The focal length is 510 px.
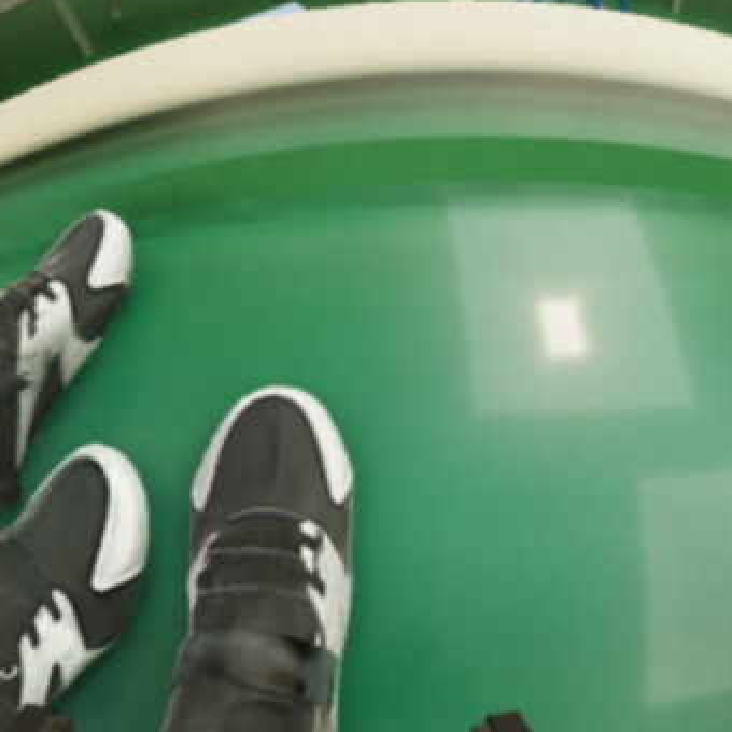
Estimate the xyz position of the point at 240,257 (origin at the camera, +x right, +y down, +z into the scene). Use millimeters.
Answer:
(-85, -76, 338)

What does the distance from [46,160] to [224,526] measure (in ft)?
1.236

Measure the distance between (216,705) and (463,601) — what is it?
0.139 meters

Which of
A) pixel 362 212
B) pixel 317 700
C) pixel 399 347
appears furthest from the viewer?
pixel 362 212

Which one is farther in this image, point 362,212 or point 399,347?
point 362,212

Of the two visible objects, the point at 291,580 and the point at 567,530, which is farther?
the point at 567,530

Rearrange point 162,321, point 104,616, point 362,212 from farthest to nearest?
point 362,212 → point 162,321 → point 104,616

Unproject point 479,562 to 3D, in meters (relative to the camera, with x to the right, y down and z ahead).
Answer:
(0.059, 0.097, 0.238)

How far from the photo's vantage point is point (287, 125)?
1.107 ft

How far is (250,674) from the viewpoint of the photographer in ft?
0.468

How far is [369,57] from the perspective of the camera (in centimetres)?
37.4

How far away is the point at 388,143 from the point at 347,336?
0.137 m

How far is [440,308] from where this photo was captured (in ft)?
1.003

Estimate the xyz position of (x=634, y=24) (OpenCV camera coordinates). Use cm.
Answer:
(28.5, -35.4, 39.7)

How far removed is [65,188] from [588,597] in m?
0.454

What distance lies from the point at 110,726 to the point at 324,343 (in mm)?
259

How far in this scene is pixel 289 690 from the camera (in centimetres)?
14.3

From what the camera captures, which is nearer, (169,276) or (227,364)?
(227,364)

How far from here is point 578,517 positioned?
244 millimetres

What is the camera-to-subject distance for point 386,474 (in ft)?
0.862

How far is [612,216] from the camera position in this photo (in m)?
0.332

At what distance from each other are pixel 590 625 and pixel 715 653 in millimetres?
84

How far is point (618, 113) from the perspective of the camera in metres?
0.325
